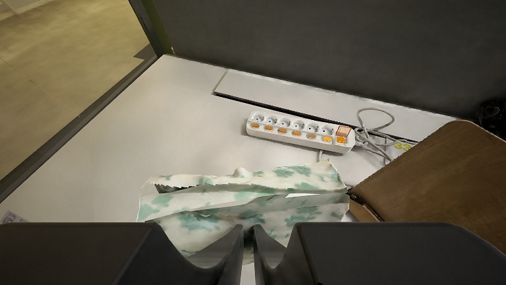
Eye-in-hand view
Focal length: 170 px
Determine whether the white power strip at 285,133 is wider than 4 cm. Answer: Yes
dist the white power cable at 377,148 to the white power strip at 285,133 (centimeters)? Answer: About 25.1 cm
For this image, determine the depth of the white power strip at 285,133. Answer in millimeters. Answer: About 491 mm
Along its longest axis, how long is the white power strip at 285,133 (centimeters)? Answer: About 34.0 cm
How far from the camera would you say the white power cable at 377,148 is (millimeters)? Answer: About 457 mm
